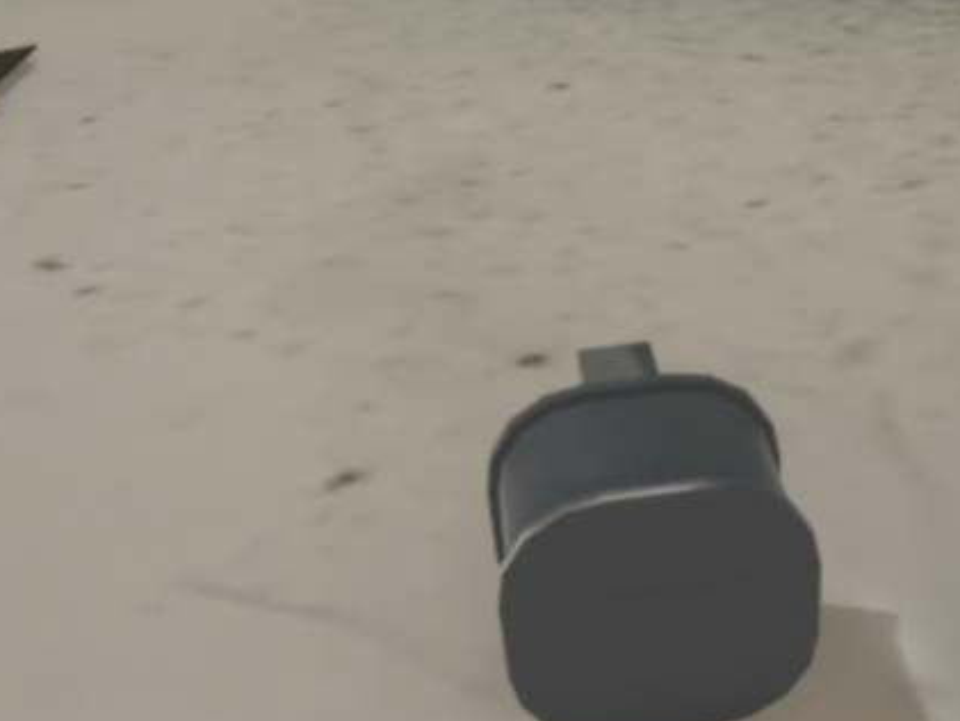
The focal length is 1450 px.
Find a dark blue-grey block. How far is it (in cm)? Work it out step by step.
Location: (641, 551)
Edge pixels: (497, 560), (804, 516)
Size in the image = √((804 − 497)² + (560 − 516)²) = 310 px
Physical size ≈ 2.9 cm
Distance = focal length × physical size / size in the image = 1450 × 2.9 / 310 = 13.6 cm
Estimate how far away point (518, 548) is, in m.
0.131
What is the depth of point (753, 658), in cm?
14.4
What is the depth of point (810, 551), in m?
0.137
